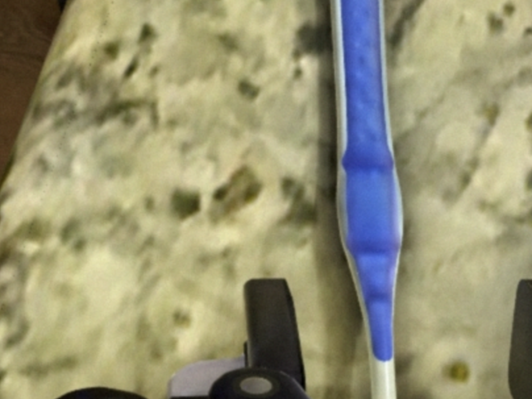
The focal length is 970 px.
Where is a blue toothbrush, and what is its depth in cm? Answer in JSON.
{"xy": [360, 190], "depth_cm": 19.4}
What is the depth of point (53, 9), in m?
1.11
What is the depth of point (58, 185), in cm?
20.6
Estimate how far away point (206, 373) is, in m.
0.14
